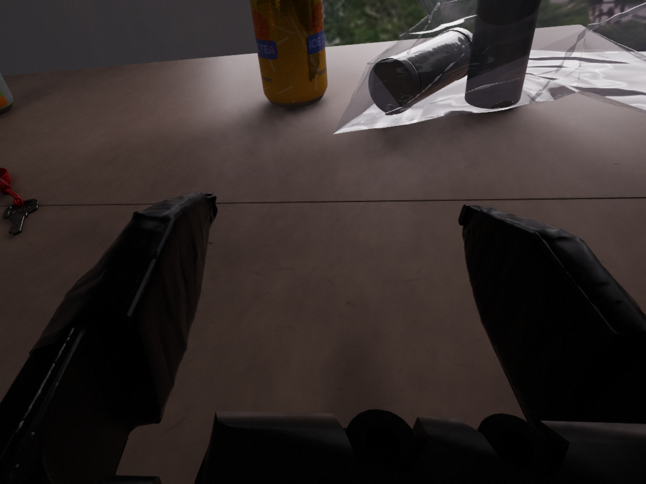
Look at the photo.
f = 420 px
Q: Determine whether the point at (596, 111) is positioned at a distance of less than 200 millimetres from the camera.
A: no
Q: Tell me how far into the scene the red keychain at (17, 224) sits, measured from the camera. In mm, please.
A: 279 millimetres
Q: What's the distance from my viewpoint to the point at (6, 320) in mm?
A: 208 millimetres
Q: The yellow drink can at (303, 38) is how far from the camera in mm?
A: 373 millimetres
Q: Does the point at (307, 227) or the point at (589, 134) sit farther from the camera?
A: the point at (589, 134)
